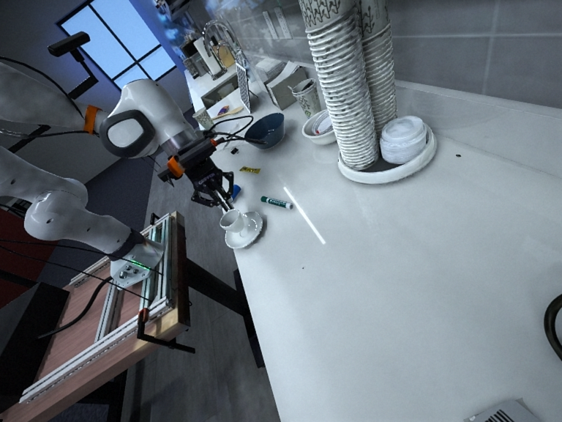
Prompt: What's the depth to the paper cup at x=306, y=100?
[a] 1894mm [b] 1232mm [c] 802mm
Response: [c] 802mm

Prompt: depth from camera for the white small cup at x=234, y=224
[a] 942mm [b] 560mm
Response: [b] 560mm

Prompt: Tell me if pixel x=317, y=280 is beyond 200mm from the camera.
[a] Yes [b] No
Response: [a] Yes

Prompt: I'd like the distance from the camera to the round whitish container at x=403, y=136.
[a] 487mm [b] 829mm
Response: [a] 487mm

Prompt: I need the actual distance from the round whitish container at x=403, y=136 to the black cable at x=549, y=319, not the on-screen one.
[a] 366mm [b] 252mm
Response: [a] 366mm

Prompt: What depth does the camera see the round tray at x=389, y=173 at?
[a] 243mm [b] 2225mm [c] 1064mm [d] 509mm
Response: [d] 509mm

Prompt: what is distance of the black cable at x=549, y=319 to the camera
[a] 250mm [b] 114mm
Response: [a] 250mm

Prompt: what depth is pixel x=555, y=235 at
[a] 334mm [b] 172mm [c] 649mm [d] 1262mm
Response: [a] 334mm

